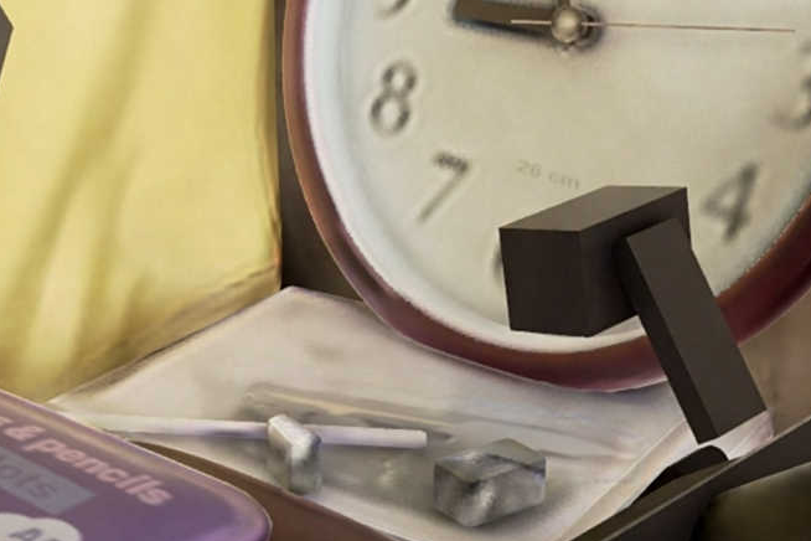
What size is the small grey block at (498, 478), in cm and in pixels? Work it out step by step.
Real span ≈ 3.7 cm
Endpoints: (432, 500), (545, 463)
Apparent span = √((545 − 432)² + (500 − 463)²) = 119 px
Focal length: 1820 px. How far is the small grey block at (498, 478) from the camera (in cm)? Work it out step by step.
Depth = focal length × real span / apparent span = 1820 × 3.7 / 119 = 56.6 cm
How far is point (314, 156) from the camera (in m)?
0.725
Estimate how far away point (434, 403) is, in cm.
64.5
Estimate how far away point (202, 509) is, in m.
0.475
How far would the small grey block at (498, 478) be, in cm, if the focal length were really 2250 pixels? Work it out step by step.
Depth = focal length × real span / apparent span = 2250 × 3.7 / 119 = 70.0 cm
